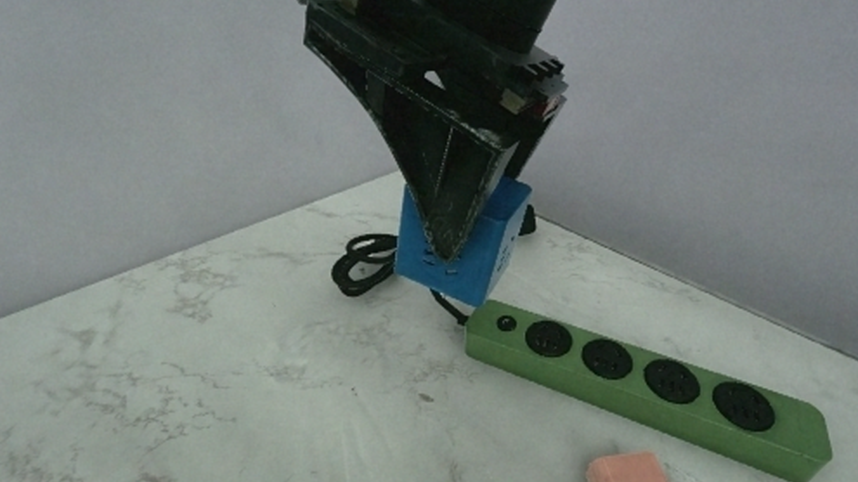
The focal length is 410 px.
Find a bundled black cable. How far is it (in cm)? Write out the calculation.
Pixel: (342, 267)
Edges: (353, 239), (380, 282)
Size in pixels = sqrt((380 - 353)^2 + (282 - 239)^2) = 51 px
Actual size: about 5.1 cm
Depth = focal length * actual size / size in pixels = 410 * 5.1 / 51 = 41.0 cm
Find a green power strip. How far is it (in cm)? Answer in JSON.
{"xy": [798, 425], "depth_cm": 26.2}
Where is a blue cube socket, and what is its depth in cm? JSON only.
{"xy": [411, 255], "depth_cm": 23.4}
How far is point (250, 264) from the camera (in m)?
0.44
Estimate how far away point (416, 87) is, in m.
0.17
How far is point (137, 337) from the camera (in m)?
0.36
